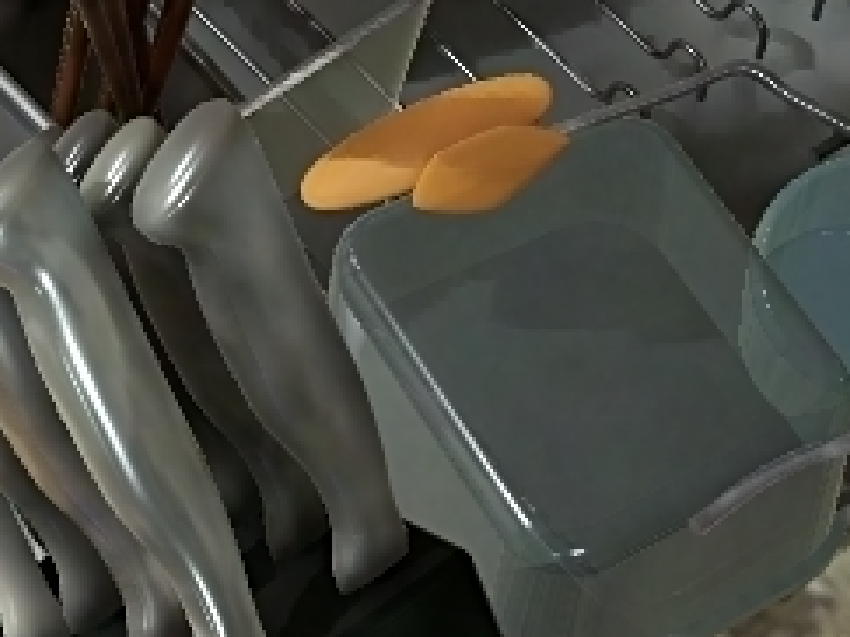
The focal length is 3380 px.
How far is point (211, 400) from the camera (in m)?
0.818
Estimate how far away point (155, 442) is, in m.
0.779
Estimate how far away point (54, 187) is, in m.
0.762
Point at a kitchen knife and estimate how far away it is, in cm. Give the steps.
Position in the image: (82, 351)
Edges: (80, 451), (177, 402)
Apparent size = sqrt((177 - 80)^2 + (451 - 402)^2) = 109 px
True size ≈ 2.5 cm
Depth = focal length * true size / apparent size = 3380 * 2.5 / 109 = 77.5 cm
